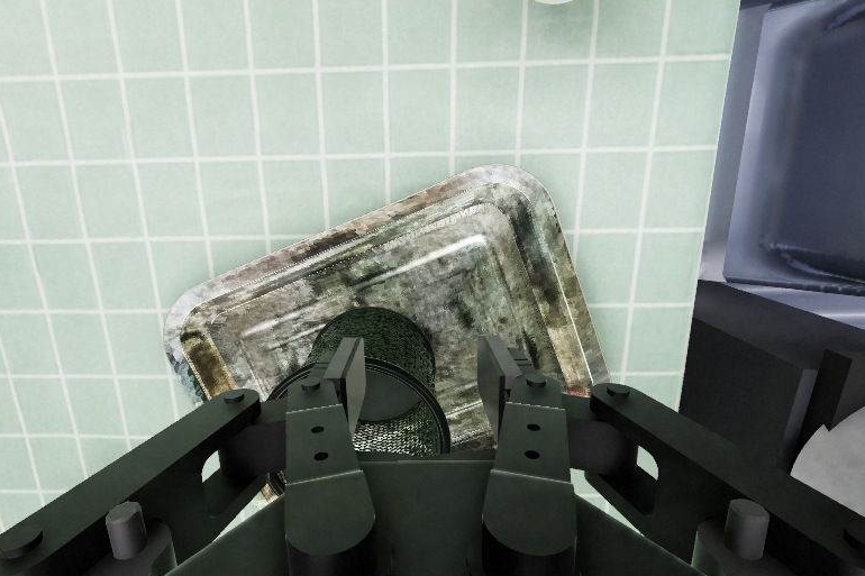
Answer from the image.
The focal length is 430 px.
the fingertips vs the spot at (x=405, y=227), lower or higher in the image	lower
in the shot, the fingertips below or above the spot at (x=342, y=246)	below
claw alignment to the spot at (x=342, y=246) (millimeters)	46 left and 27 up
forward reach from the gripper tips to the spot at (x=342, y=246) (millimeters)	113
